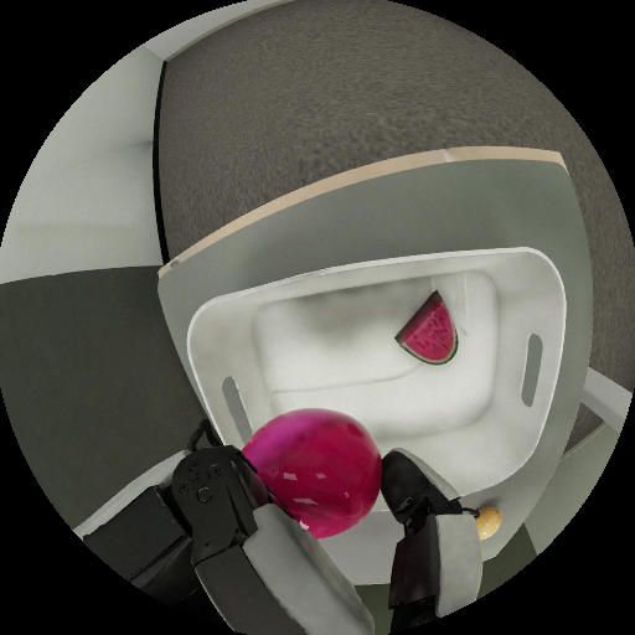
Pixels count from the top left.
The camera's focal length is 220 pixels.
the point at (362, 215) depth	7.6 in
depth of the point at (137, 274)	15.4 in
the point at (454, 130) depth estimate	27.7 in
